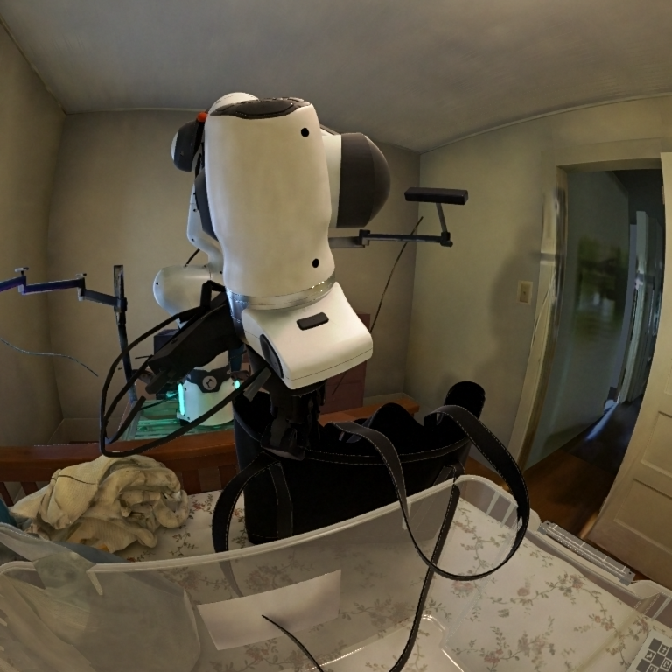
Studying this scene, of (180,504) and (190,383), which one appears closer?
(180,504)

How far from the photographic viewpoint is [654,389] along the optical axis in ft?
3.324

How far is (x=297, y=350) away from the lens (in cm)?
20.3

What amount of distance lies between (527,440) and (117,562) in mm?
2188

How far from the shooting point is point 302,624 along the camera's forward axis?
0.914ft

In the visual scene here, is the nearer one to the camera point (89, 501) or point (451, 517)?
point (451, 517)

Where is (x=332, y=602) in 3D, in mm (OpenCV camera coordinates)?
(-4, 300, 291)

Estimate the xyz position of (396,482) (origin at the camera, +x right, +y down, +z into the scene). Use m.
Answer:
(0.058, 0.140, 0.294)

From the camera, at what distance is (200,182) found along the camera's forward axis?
230 millimetres

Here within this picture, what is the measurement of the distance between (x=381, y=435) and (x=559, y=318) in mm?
1889

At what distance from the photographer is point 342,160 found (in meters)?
0.262

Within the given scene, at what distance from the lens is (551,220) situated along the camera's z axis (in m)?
1.568

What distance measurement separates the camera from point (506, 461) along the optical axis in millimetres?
335

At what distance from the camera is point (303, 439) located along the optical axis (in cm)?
33.0

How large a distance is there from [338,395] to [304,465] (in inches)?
73.77

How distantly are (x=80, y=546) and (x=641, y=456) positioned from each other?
1.942 metres

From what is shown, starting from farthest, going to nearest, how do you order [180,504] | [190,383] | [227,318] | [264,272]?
[190,383] > [180,504] > [227,318] > [264,272]
